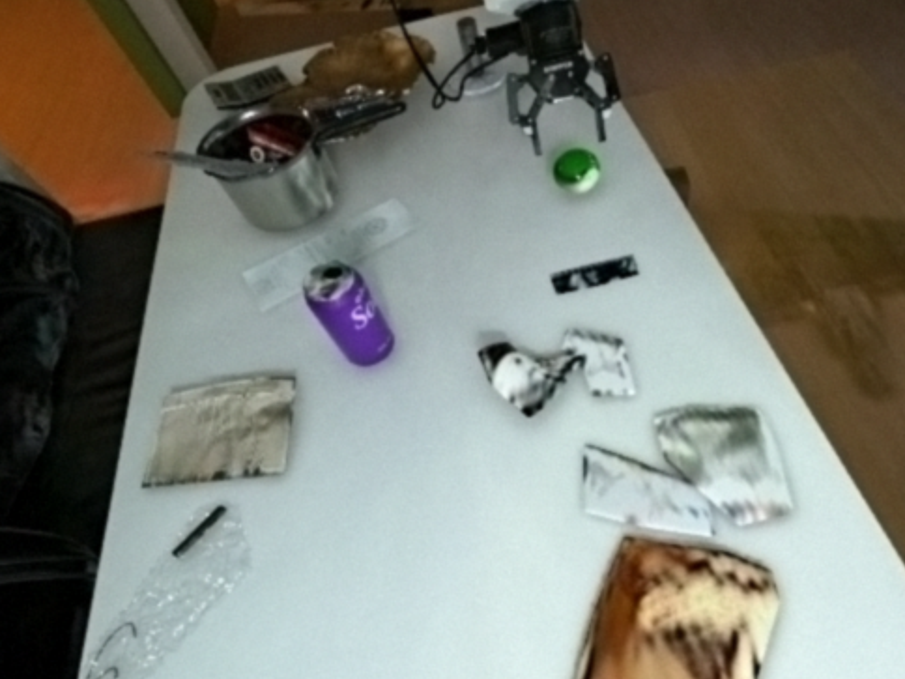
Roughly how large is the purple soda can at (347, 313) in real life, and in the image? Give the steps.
Actual size ≈ 12.7 cm
Endpoints: (320, 263), (375, 363)
Apparent size = √((375 − 320)² + (363 − 263)²) = 114 px
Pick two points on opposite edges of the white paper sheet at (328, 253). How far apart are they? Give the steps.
Actual size ≈ 24.6 cm
Endpoints: (252, 292), (410, 213)
Apparent size = √((410 − 252)² + (292 − 213)²) = 177 px
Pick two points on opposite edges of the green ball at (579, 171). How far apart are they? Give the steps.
Actual size ≈ 6.4 cm
Endpoints: (553, 171), (600, 171)
Apparent size = 600 − 553 = 47 px
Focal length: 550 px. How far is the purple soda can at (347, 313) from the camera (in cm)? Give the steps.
Depth = focal length × actual size / apparent size = 550 × 12.7 / 114 = 61.3 cm
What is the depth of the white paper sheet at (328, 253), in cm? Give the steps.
Depth = focal length × actual size / apparent size = 550 × 24.6 / 177 = 76.4 cm
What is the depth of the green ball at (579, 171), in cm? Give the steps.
Depth = focal length × actual size / apparent size = 550 × 6.4 / 47 = 74.9 cm
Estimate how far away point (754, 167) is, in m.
1.849
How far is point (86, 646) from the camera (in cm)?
53.0
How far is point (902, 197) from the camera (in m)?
1.704
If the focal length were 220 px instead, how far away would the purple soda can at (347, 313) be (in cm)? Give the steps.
Depth = focal length × actual size / apparent size = 220 × 12.7 / 114 = 24.5 cm
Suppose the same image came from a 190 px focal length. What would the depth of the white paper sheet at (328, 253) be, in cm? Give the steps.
Depth = focal length × actual size / apparent size = 190 × 24.6 / 177 = 26.4 cm
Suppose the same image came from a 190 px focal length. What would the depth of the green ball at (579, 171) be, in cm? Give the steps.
Depth = focal length × actual size / apparent size = 190 × 6.4 / 47 = 25.9 cm
